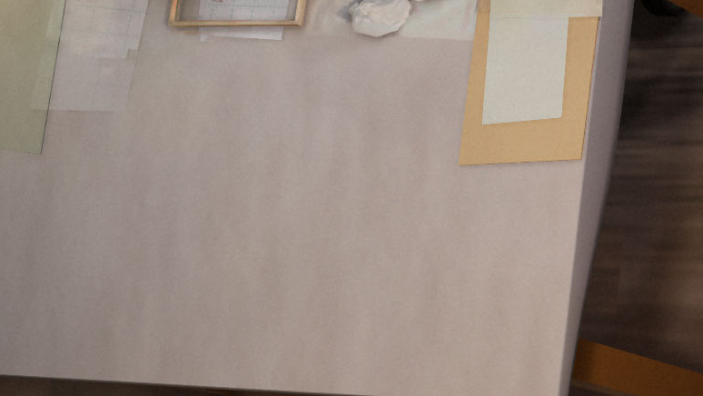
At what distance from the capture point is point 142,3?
5.043m

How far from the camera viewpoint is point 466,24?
457.7cm

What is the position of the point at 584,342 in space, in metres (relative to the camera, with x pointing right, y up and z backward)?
(0.398, -0.248, -4.504)

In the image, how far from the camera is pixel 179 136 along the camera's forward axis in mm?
4921

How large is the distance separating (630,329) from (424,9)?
3.269ft

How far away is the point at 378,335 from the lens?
4.559 metres

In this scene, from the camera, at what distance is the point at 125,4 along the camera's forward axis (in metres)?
5.068

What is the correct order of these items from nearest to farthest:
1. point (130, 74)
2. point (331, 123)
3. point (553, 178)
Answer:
1. point (553, 178)
2. point (331, 123)
3. point (130, 74)

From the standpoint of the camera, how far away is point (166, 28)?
4.994 metres

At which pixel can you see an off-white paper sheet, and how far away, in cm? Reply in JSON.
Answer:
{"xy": [535, 63], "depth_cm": 446.9}

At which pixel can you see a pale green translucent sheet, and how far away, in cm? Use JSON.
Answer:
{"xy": [3, 100], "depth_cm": 521.0}

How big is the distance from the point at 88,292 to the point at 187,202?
27.8 centimetres

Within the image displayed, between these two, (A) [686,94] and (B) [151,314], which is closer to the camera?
(B) [151,314]

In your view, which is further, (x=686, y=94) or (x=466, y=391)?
(x=686, y=94)

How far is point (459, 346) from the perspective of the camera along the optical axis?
4.454 m

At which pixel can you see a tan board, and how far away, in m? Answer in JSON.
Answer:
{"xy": [512, 135], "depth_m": 4.469}

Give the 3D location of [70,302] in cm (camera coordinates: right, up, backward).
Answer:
(-53.5, -19.9, -500.3)

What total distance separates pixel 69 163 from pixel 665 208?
1.204 meters

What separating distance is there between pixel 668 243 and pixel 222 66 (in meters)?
1.023

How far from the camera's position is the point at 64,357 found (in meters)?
4.984
